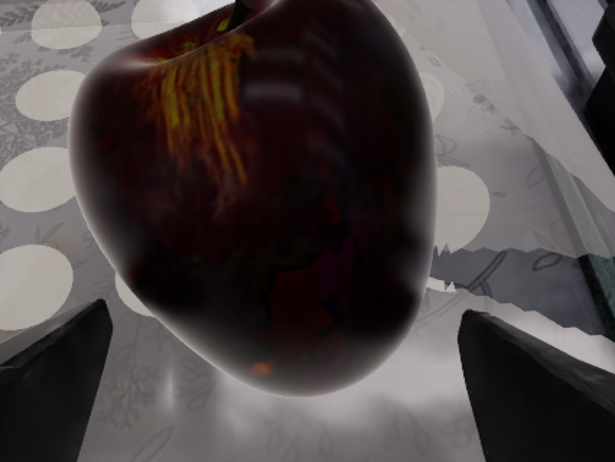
- remaining end effector advance to the spot at [103, 72]: 0.01 m
- the spot at [404, 62] left/right from fingers: Right: 0.02 m
- forward gap from the fingertips along the approach axis to the spot at [565, 36]: 0.14 m
